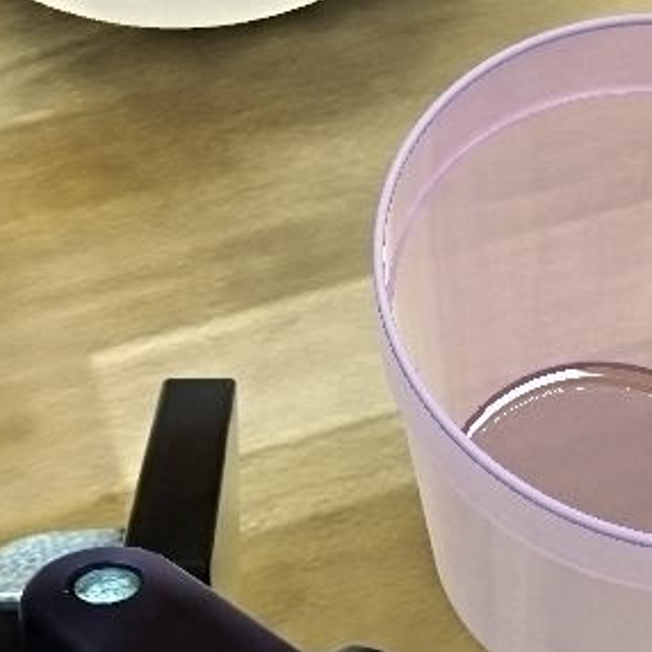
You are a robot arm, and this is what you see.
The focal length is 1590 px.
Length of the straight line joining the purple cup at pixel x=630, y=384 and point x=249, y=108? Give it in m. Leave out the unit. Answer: 0.092
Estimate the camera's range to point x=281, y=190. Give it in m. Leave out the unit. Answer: 0.292
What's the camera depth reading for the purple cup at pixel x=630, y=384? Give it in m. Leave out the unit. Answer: 0.262
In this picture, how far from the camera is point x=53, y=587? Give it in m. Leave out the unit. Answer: 0.111
